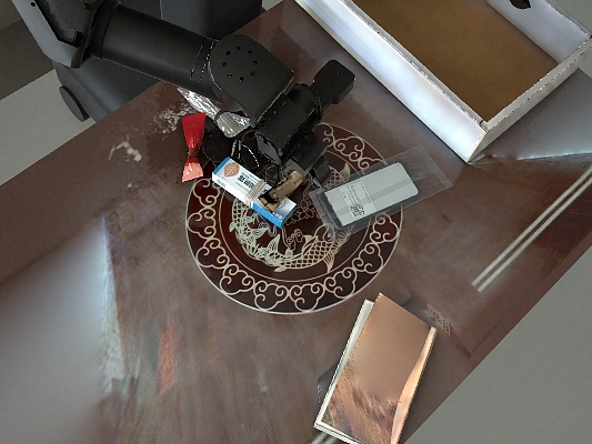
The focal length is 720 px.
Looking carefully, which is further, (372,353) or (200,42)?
(372,353)

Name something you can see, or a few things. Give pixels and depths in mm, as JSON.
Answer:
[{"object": "thick book", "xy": [404, 349], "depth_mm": 1108}, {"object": "blue white ointment carton", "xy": [254, 185], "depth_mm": 1212}, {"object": "flat rectangular package", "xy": [365, 204], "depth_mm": 1239}, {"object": "red packet", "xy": [191, 171], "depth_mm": 1227}]

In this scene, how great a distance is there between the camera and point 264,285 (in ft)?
3.83

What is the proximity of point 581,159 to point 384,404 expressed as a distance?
0.62 metres

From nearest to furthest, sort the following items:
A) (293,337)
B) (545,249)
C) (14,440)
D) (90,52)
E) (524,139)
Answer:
(90,52)
(14,440)
(293,337)
(545,249)
(524,139)

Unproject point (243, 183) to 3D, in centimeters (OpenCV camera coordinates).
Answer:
(-8.8, -6.4, 121.4)

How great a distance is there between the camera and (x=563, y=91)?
140.6 cm

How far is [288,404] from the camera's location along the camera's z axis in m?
1.09

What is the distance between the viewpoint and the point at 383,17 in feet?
4.69

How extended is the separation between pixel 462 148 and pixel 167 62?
0.59 m

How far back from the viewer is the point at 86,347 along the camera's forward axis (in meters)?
1.09

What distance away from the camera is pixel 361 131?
1315 mm

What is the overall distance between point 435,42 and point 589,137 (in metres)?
0.34

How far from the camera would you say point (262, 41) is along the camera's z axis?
1378 millimetres

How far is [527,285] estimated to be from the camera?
48.00 inches

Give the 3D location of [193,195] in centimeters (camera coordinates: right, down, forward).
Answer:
(-17.3, -4.4, 122.4)

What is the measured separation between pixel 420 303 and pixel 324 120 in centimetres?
37.7

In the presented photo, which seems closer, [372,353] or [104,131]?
[372,353]
